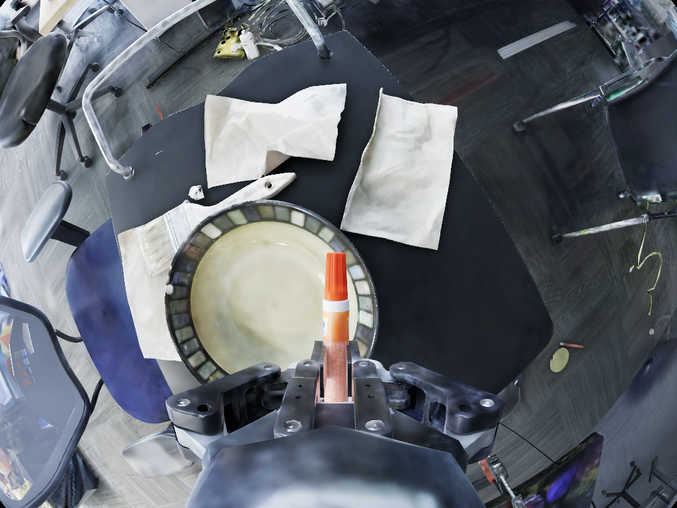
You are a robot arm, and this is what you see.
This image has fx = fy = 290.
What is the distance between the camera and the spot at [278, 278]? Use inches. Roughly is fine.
Roughly 11 in from the viewpoint.
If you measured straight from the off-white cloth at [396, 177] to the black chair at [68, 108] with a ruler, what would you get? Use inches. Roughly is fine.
Best guess: 64 in.
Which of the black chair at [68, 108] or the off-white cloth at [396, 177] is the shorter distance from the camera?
The closer one is the off-white cloth.
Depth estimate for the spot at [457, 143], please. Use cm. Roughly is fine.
100 cm, roughly.
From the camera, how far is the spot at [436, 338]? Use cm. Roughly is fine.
30 cm or so.
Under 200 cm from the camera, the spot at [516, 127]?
Yes
